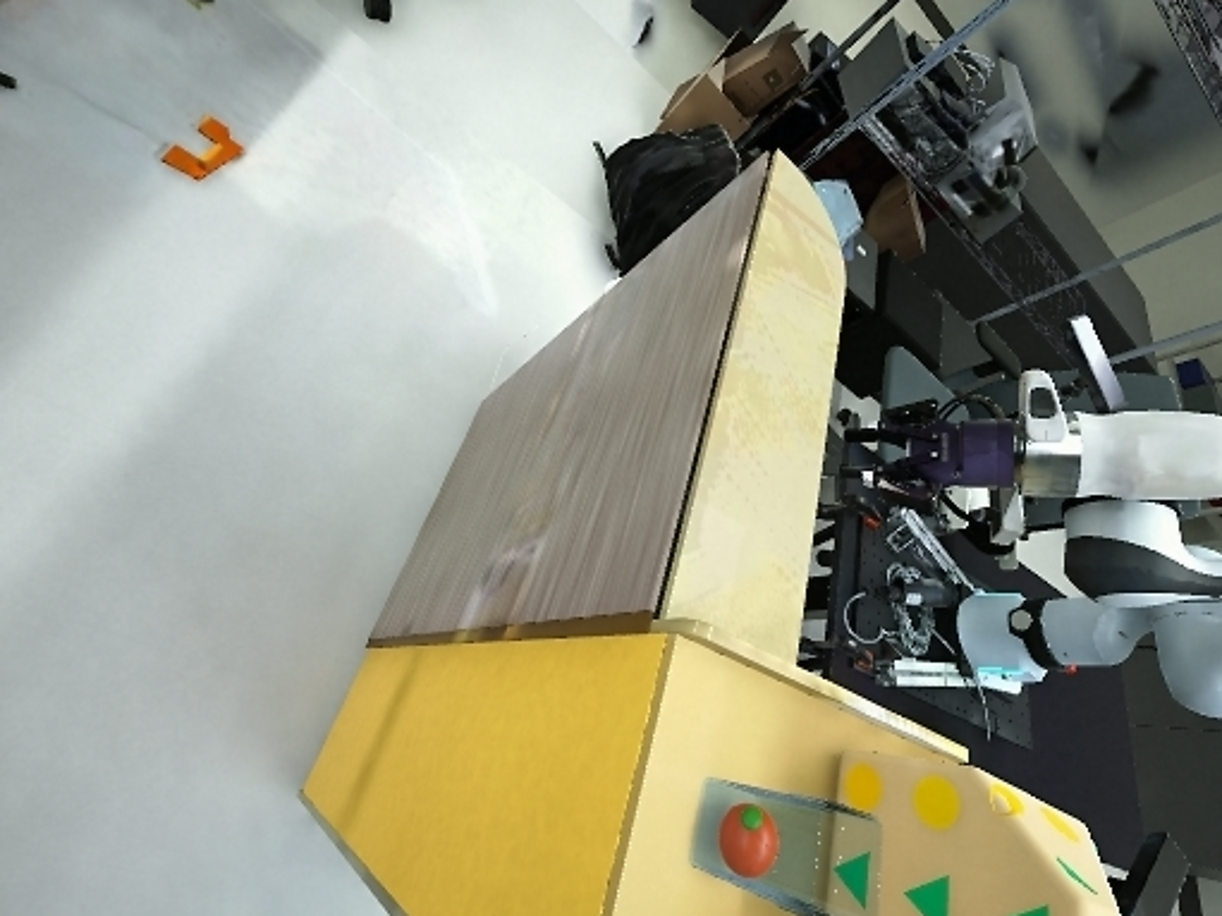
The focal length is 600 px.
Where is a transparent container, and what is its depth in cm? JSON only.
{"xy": [826, 838], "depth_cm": 39.1}
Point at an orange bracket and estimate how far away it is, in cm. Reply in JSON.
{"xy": [192, 163], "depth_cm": 125.8}
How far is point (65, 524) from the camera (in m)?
1.005
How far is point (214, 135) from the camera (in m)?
1.298
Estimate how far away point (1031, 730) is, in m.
1.304
